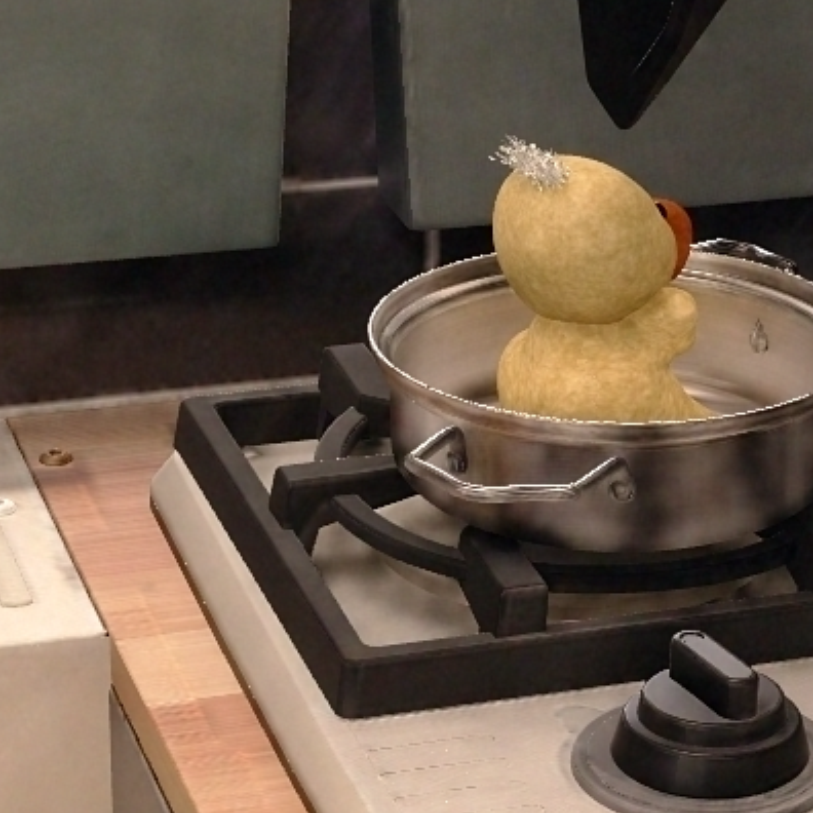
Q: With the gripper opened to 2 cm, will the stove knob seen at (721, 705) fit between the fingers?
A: no
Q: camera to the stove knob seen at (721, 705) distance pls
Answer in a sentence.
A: In camera coordinates, the stove knob seen at (721, 705) has a depth of 63.6 cm.
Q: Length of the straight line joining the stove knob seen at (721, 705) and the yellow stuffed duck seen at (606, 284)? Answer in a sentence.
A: Measured in 3D, the distance from the stove knob seen at (721, 705) to the yellow stuffed duck seen at (606, 284) is 9.3 cm.
